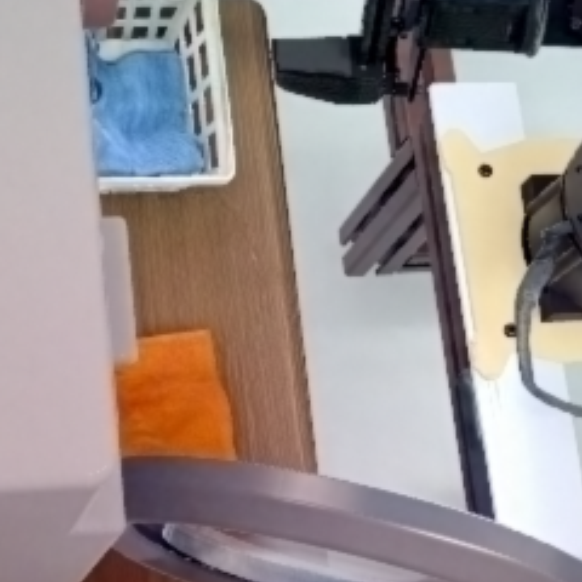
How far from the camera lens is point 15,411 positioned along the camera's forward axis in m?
0.399

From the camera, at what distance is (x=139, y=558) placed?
727mm

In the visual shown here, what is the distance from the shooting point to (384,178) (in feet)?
3.315

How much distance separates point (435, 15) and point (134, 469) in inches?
8.77

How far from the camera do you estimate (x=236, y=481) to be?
58.0cm

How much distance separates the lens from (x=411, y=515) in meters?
0.568

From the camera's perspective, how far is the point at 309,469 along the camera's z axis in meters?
0.915

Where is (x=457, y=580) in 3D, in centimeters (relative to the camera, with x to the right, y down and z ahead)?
(6.5, 11.3, 57.5)

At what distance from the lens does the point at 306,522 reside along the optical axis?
0.570 meters

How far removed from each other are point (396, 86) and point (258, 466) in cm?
18.1

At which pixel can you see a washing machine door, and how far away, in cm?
(180, 534), 71.6 cm

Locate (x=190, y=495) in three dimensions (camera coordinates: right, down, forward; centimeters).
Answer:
(-4.0, 8.3, 59.0)

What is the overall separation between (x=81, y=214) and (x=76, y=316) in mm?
31

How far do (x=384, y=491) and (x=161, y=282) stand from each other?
38.9 cm

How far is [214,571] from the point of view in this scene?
0.759m
